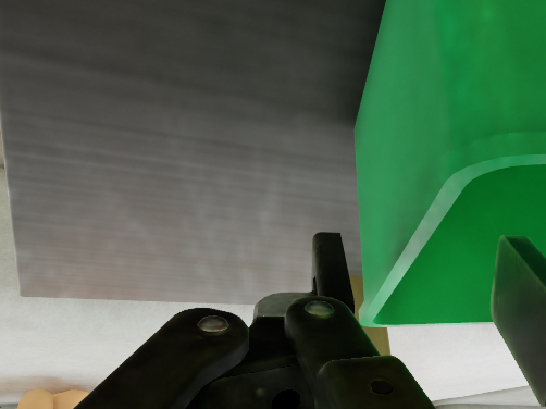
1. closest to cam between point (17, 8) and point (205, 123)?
Point (17, 8).
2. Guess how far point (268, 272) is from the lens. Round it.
About 45 cm.
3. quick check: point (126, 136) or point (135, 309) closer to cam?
Point (126, 136).
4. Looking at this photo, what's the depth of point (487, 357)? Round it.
About 79 cm.
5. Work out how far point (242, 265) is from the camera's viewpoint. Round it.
About 44 cm.
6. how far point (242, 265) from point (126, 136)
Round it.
About 19 cm.
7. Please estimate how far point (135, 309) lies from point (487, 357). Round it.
About 42 cm.
